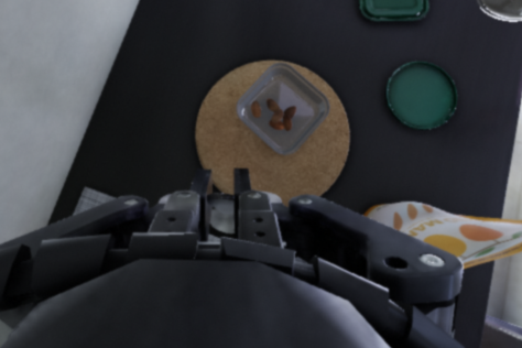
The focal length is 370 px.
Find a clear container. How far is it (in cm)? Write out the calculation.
Pixel: (294, 91)
Opposite edges: (255, 82), (311, 134)
Span in the image = √((311 - 255)² + (134 - 82)²) = 76 px
Actual span ≈ 8.7 cm
Depth = focal length × actual span / span in the image = 370 × 8.7 / 76 = 42.4 cm
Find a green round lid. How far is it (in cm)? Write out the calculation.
Pixel: (415, 95)
Opposite edges: (385, 95), (457, 95)
Span in the image = 457 - 385 = 72 px
Actual span ≈ 8.8 cm
Depth = focal length × actual span / span in the image = 370 × 8.8 / 72 = 45.2 cm
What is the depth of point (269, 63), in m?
0.461
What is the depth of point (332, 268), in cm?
6.4
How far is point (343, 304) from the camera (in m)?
0.053
